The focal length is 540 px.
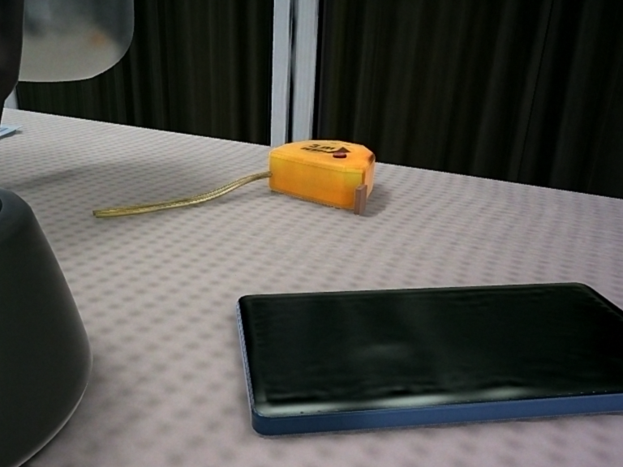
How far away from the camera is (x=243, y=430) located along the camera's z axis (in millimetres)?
161

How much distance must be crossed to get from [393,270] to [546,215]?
0.146m

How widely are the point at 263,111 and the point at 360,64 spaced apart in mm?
143

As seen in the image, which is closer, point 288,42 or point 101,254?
point 101,254

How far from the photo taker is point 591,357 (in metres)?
0.193

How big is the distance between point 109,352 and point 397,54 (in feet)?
1.881

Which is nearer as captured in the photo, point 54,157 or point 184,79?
point 54,157

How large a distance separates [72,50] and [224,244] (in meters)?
0.155

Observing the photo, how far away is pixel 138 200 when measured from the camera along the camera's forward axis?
354 mm

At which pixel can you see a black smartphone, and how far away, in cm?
(524,360), 18.9 cm

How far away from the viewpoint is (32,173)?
405 mm

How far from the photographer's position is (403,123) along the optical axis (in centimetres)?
70.2

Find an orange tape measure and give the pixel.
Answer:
[311,181]

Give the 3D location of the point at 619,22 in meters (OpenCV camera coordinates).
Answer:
(0.362, -0.249, 0.659)

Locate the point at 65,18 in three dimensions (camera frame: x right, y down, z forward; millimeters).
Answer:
(-144, -126, 306)

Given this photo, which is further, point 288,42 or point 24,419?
point 288,42

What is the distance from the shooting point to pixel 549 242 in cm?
31.6

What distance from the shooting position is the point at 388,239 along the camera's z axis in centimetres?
30.9

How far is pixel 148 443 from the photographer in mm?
154
